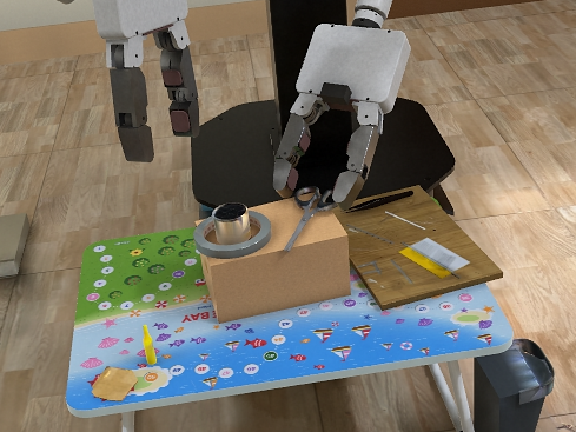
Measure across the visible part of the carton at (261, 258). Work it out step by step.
Physical span ≈ 22.3 cm
Edge pixels: (202, 272), (347, 240)
Span in the image = sqrt((347 - 202)^2 + (272 - 240)^2) = 148 px
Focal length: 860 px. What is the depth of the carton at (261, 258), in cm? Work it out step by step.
Distance = focal length * physical span / span in the image = 860 * 22.3 / 148 = 129.6 cm
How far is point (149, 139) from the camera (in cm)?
113.0
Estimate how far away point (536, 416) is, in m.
1.290
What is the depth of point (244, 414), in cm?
149.7
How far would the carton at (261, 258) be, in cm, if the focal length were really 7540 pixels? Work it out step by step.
Distance = focal length * physical span / span in the image = 7540 * 22.3 / 148 = 1136.1 cm
